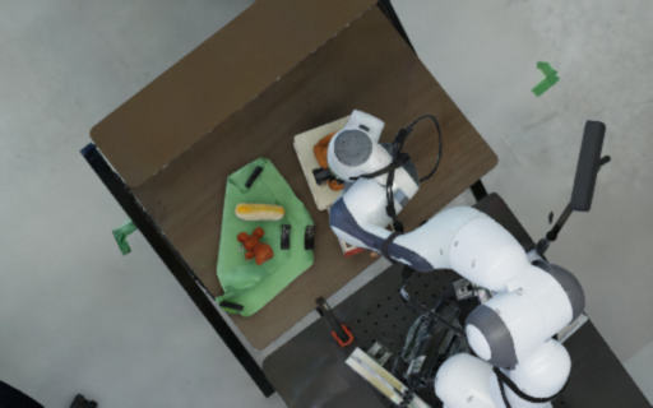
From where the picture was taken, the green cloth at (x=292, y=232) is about 4.43m away.
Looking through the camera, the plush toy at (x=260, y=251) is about 4.38m away.
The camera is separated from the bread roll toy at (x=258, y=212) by 4.40m.
